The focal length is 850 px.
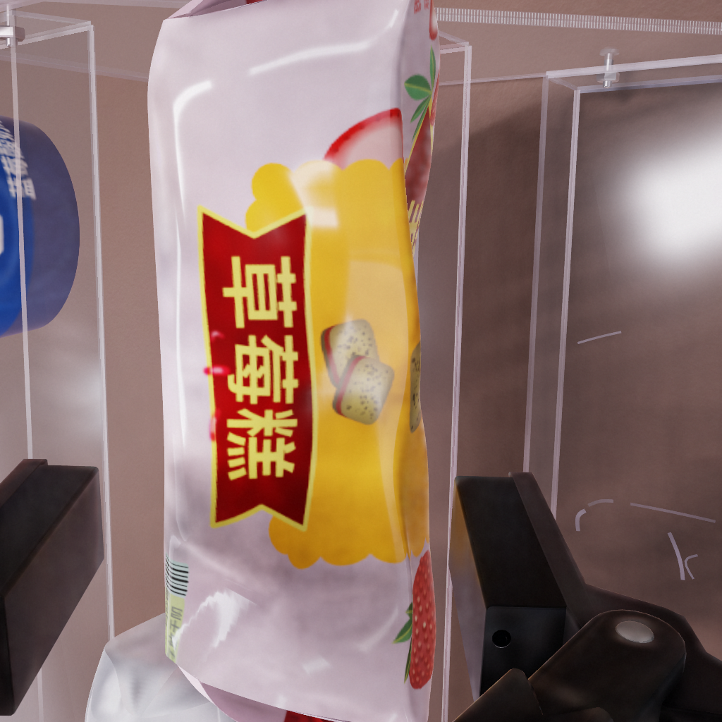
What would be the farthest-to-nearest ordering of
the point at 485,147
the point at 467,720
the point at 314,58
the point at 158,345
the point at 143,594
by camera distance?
the point at 143,594, the point at 158,345, the point at 485,147, the point at 314,58, the point at 467,720

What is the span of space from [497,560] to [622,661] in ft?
0.108

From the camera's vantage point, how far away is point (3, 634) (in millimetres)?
119

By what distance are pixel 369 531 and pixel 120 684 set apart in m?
0.094

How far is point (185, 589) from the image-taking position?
19.3 cm

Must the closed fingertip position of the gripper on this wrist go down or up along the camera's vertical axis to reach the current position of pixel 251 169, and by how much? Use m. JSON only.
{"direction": "up", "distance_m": 0.064}

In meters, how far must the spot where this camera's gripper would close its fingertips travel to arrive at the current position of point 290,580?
0.019

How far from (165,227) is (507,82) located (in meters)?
0.194

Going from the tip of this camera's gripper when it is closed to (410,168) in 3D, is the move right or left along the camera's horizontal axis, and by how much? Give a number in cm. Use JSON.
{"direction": "right", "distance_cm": 2.7}

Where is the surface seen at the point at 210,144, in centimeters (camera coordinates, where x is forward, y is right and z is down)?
(16.4, -2.9, -4.2)

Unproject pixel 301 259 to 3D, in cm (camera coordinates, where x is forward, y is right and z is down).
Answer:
(16.6, -1.2, -2.0)

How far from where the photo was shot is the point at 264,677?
0.183 m

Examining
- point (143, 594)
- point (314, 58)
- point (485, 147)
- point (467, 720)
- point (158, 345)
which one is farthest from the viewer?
point (143, 594)

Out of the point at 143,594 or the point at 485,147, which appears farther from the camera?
the point at 143,594

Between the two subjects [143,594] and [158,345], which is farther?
[143,594]

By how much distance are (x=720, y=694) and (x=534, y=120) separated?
25.3 cm

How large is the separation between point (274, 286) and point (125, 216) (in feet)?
1.113

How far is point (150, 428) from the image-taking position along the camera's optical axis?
0.487 metres

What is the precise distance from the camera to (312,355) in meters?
0.170

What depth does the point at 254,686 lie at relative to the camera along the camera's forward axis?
0.184m

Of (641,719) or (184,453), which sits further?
(184,453)

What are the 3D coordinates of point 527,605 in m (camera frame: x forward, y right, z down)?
(0.118, 0.023, 0.034)

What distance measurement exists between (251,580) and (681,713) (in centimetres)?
10.0

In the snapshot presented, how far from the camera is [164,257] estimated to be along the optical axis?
175mm

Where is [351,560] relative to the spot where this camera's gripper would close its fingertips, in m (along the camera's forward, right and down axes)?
(0.002, 0.014, 0.015)

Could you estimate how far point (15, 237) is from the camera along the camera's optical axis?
0.221 metres

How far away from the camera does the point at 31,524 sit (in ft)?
0.449
